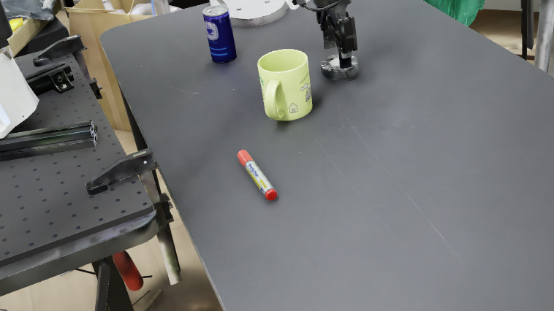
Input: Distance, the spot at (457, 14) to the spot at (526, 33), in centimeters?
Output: about 98 centimeters
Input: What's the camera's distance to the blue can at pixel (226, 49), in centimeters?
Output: about 138 centimeters
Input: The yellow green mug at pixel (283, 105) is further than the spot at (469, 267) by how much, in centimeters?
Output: about 32 centimeters
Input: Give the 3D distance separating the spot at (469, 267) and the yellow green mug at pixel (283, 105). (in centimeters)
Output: about 45 centimeters
